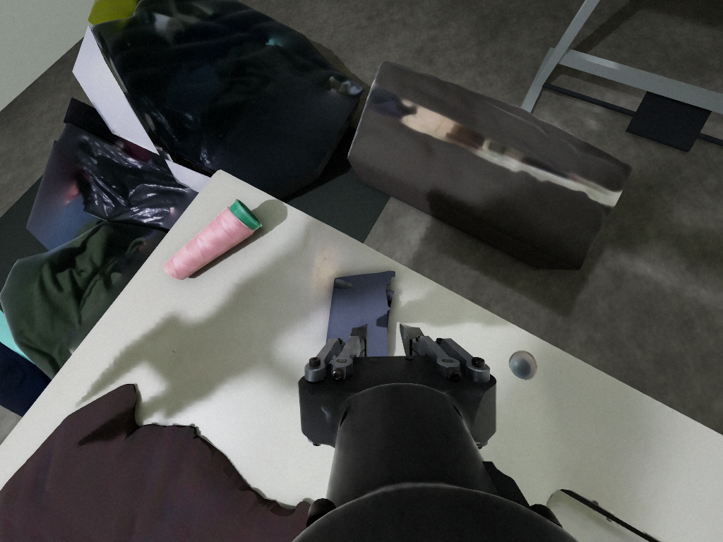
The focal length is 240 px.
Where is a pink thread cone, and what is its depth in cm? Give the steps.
Position in the image: (190, 257)
Edges: (172, 277), (250, 211)
Apparent size = sqrt((250 - 172)^2 + (277 - 211)^2) = 102 px
Physical size ≈ 10.9 cm
Distance = focal length * physical size / apparent size = 240 * 10.9 / 102 = 25.6 cm
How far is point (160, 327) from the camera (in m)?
0.264
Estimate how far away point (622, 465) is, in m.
0.212
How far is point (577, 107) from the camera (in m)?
1.232
